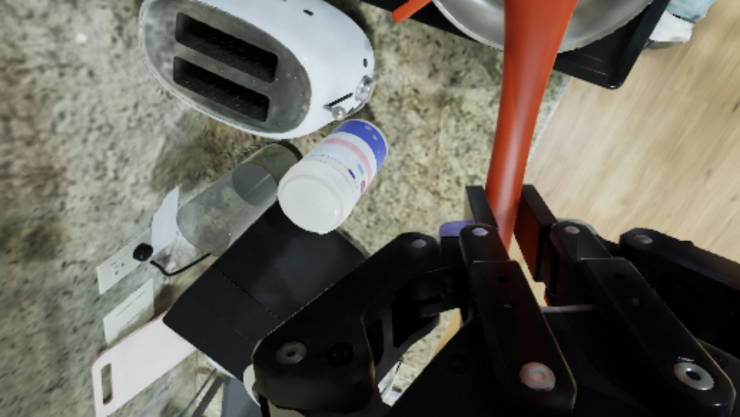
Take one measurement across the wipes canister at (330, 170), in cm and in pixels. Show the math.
Physical span: about 10.2 cm
Edges: (310, 150), (359, 199)
Apparent span = sqrt((359 - 310)^2 + (199 - 150)^2) = 69 px
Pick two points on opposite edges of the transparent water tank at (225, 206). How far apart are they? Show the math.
Physical span: about 24.5 cm
Edges: (187, 242), (293, 144)
Apparent span = sqrt((293 - 187)^2 + (242 - 144)^2) = 144 px
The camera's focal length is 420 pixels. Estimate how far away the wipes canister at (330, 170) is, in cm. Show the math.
Distance from the camera = focal length * physical span / apparent span = 420 * 10.2 / 69 = 62.1 cm
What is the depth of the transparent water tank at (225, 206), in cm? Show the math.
Distance from the camera = focal length * physical span / apparent span = 420 * 24.5 / 144 = 71.5 cm
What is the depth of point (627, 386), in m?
0.076
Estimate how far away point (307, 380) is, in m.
0.076
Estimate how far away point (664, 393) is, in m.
0.068
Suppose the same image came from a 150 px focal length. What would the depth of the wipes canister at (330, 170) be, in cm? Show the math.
Distance from the camera = focal length * physical span / apparent span = 150 * 10.2 / 69 = 22.2 cm
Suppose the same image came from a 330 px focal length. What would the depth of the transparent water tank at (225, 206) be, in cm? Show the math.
Distance from the camera = focal length * physical span / apparent span = 330 * 24.5 / 144 = 56.1 cm
